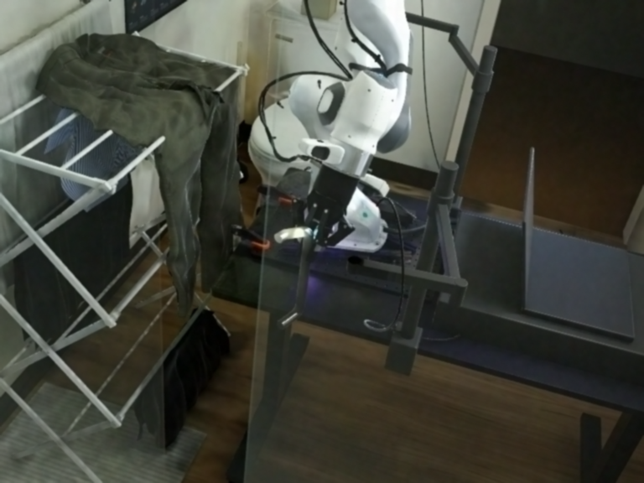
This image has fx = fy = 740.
Check whether pixel column 175, row 158 lies at a greater depth than pixel column 190, row 290. Yes or no?
no
If you measured straight from pixel column 239, row 390 to pixel column 190, row 290 with a ruler, what would you get in meters? No need to be exact.
0.6
Say whether pixel column 249, row 345 sits closer to the lens than pixel column 183, row 300 does. Yes or no?
no
In this picture, how far from the camera is pixel column 219, row 217 in meters? No need to be exact.
2.1
Give me the depth of pixel column 188, row 343. Answer in meters. No need to be exact.
2.2
How much distance separates the camera from pixel column 239, row 390 in meters? No need to be exact.
2.5
